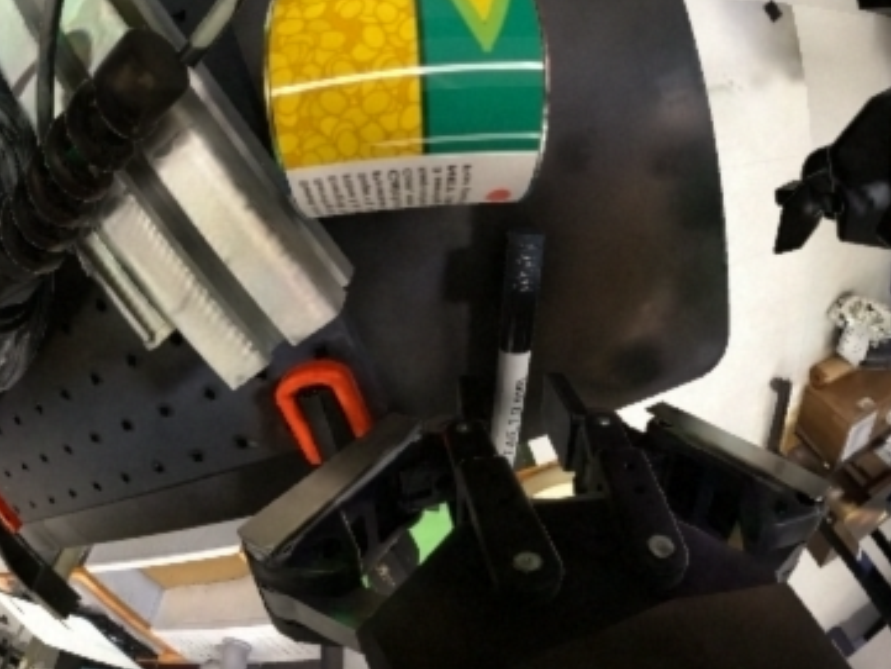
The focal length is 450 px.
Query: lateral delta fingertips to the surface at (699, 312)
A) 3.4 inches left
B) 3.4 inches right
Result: B
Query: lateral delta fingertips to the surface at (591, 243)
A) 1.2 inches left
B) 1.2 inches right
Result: B
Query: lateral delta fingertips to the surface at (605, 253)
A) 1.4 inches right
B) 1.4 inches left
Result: A
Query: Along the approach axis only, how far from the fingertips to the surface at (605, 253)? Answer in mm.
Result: 8 millimetres
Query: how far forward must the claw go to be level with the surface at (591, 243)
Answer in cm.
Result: 0.7 centimetres
